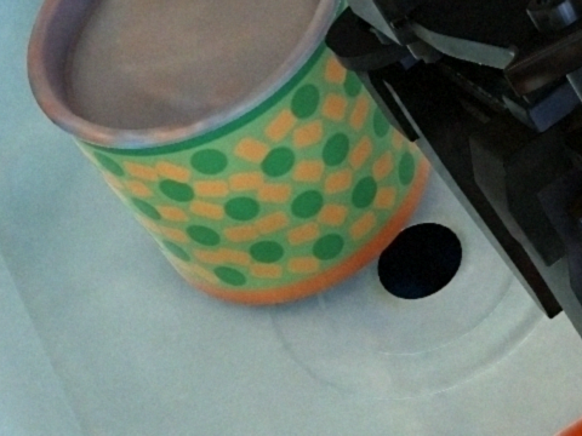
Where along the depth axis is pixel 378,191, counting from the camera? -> It's 30.1cm away.
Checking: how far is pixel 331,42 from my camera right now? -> 22.8cm or so.
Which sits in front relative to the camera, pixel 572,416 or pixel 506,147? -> Pixel 506,147, it seems.
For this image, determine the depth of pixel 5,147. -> I'd estimate 37.0cm.
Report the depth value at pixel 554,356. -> About 28.4cm.
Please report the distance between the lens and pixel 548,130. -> Maybe 17.9cm.
